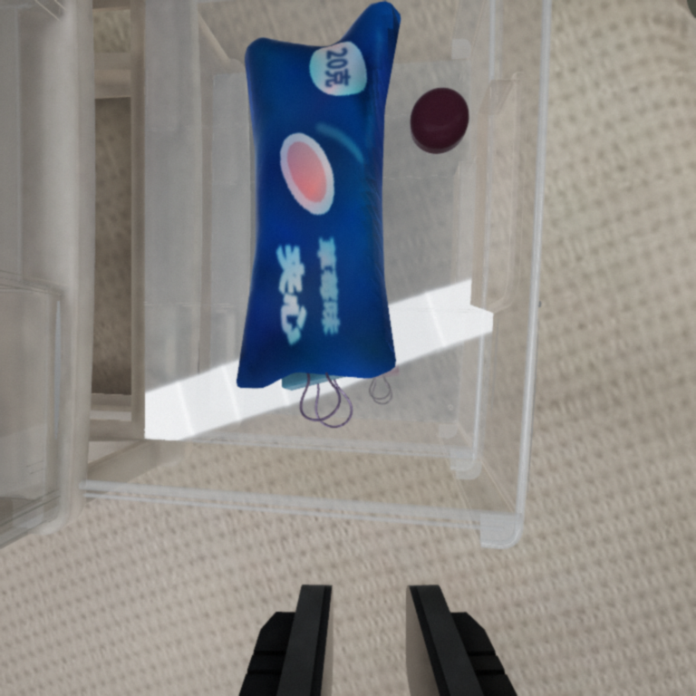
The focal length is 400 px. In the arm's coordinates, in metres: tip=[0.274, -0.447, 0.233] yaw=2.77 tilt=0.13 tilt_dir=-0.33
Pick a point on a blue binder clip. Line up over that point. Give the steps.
Blue binder clip: pixel (298, 382)
Where the gripper would land: (389, 444)
Error right in the image ~ -0.032 m
Error up in the image ~ 0.047 m
Image right, in the arm's axes = (cos(yaw), sin(yaw)) = (cos(2.77), sin(2.77)) = (-0.932, 0.363)
Image up, in the arm's axes = (-sin(yaw), cos(yaw)) = (-0.363, -0.932)
Move = error right * image right + error up * image up = -0.032 * (-0.932, 0.363) + 0.047 * (-0.363, -0.932) = (0.013, -0.055) m
New position = tip + move = (0.274, -0.447) + (0.013, -0.055) = (0.287, -0.502) m
Length of the move = sqrt(0.013**2 + (-0.055)**2) = 0.057 m
Lined up before moving (within 0.02 m)? 0.057 >= 0.02, so no
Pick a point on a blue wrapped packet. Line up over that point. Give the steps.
Blue wrapped packet: pixel (297, 214)
Where the gripper would land: (389, 444)
Error right in the image ~ -0.030 m
Error up in the image ~ 0.105 m
Image right, in the arm's axes = (cos(yaw), sin(yaw)) = (cos(2.77), sin(2.77)) = (-0.932, 0.363)
Image up, in the arm's axes = (-sin(yaw), cos(yaw)) = (-0.363, -0.932)
Move = error right * image right + error up * image up = -0.030 * (-0.932, 0.363) + 0.105 * (-0.363, -0.932) = (-0.010, -0.109) m
New position = tip + move = (0.274, -0.447) + (-0.010, -0.109) = (0.264, -0.556) m
Length of the move = sqrt((-0.010)**2 + (-0.109)**2) = 0.109 m
Lined up before moving (within 0.02 m)? 0.109 >= 0.02, so no
